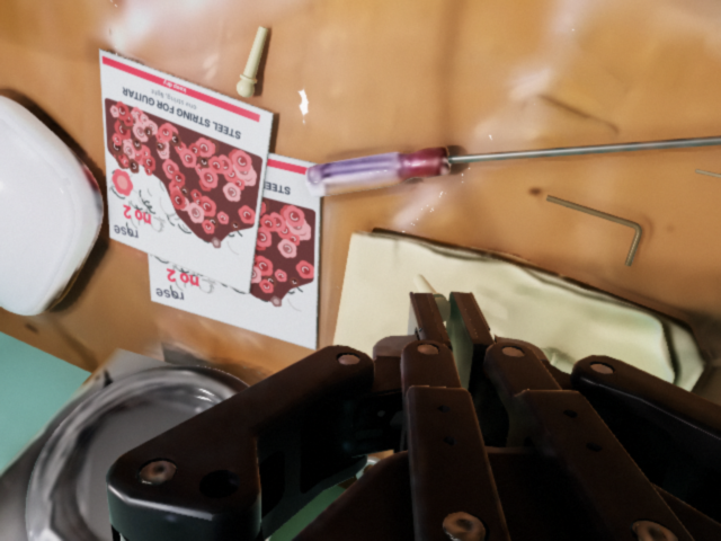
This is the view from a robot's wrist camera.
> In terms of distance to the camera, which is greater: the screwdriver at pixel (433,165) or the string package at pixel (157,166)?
string package
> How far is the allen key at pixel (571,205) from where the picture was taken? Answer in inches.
8.5
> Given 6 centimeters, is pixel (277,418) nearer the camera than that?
no
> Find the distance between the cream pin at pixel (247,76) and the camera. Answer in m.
0.239
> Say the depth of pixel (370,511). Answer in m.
0.083
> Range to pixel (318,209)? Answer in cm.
25.3
